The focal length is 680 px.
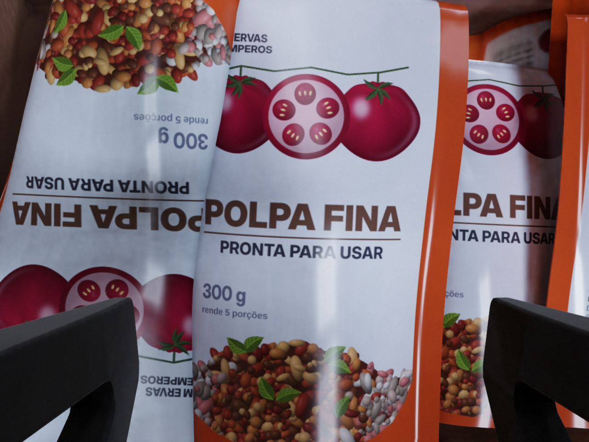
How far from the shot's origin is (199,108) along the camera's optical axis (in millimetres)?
235

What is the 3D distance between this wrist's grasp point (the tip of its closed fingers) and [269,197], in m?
0.131

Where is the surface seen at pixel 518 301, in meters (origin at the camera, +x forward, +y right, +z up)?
(0.099, 0.033, -0.012)

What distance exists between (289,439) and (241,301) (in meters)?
0.050

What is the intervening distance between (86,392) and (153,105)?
0.519 feet

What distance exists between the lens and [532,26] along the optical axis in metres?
0.319

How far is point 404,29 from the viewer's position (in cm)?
24.9

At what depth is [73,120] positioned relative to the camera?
229mm

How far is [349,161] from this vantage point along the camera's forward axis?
0.237 metres

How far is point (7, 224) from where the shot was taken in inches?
9.59

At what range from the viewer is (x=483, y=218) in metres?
0.267

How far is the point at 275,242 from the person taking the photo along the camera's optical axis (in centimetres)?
23.4

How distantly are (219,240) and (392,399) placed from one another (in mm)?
83

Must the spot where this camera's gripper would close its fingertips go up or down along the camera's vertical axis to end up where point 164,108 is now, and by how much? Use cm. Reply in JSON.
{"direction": "up", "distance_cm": 5.6}

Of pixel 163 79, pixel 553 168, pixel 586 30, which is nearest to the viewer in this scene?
pixel 163 79

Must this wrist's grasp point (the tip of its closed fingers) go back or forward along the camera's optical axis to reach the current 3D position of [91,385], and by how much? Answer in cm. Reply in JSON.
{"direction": "back", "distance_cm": 2.3}

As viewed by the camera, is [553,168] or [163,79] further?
[553,168]

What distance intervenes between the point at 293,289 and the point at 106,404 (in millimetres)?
141

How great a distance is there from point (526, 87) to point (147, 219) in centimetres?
16.5

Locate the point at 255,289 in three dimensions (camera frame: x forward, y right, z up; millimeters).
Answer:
(235, -13, -24)

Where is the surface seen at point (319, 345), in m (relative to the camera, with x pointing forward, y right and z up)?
(0.233, 0.009, -0.042)

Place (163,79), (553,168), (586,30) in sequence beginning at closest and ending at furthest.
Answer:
(163,79), (586,30), (553,168)

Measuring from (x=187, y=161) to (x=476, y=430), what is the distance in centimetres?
17.3

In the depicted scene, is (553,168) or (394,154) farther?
(553,168)

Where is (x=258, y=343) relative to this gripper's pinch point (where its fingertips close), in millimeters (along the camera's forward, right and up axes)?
(126, -15, -24)

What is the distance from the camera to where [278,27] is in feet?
0.807

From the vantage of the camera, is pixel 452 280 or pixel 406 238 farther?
pixel 452 280
